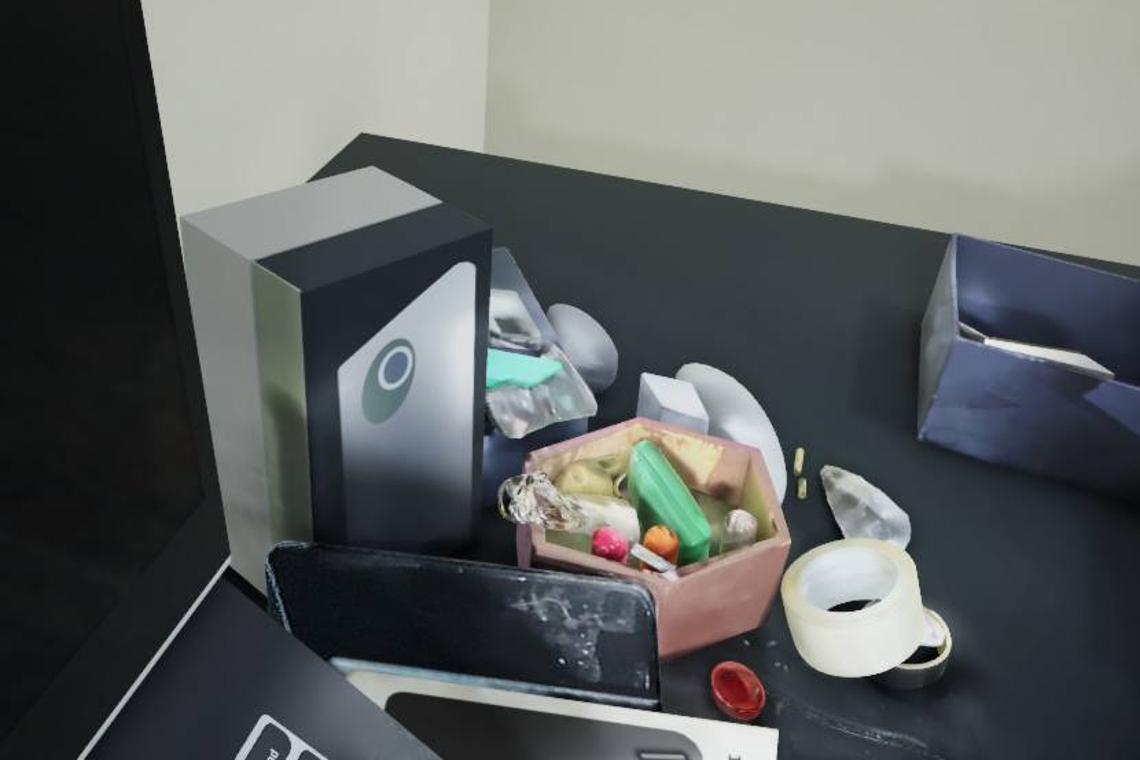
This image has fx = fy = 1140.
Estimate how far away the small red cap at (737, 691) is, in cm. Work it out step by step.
Actual size ≈ 2.7 cm
Edges: (714, 668), (759, 713)
Size in the image = √((759 - 714)² + (713 - 668)²) = 64 px
Depth = focal length × actual size / size in the image = 1140 × 2.7 / 64 = 48.1 cm
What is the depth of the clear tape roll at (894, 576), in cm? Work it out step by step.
Actual size ≈ 6.3 cm
Edges: (840, 540), (867, 675)
Size in the image = √((867 - 840)² + (675 - 540)²) = 138 px
Depth = focal length × actual size / size in the image = 1140 × 6.3 / 138 = 52.0 cm
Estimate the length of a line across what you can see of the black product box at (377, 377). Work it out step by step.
Actual size ≈ 9.5 cm
Edges: (259, 372), (486, 382)
Size in the image = √((486 - 259)² + (382 - 372)²) = 227 px
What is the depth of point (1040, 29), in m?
1.228
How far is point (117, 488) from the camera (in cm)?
21.8
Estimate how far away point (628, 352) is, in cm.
70.1
